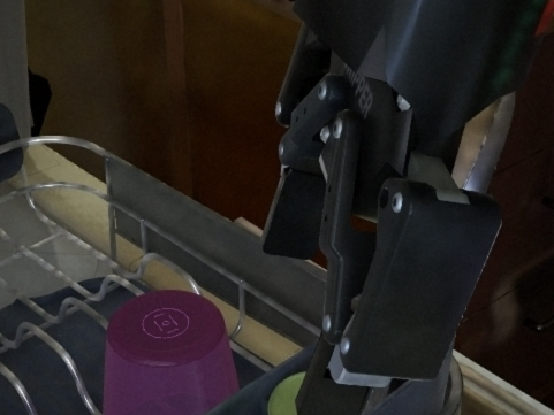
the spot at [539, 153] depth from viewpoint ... 1.39 m.
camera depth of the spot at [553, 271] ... 1.56 m.
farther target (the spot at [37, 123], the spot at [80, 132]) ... The spot at [80, 132].
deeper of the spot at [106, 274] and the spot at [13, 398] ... The spot at [106, 274].
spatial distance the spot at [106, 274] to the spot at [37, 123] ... 0.45 m.
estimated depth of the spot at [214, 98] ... 1.50 m.
